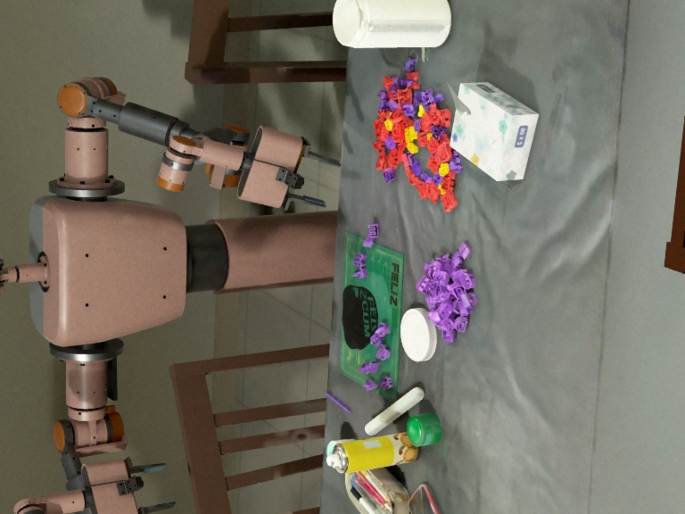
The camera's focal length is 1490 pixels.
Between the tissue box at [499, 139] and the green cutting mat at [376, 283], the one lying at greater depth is the green cutting mat.
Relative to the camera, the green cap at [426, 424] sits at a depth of 2.79 m.
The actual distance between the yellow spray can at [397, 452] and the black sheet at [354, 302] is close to 0.35 m.
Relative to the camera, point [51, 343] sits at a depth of 3.38 m.
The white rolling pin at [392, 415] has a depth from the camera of 2.91 m.
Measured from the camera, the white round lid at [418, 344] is 2.81 m away.
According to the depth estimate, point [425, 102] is 2.74 m from the camera.
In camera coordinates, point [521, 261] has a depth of 2.55 m.
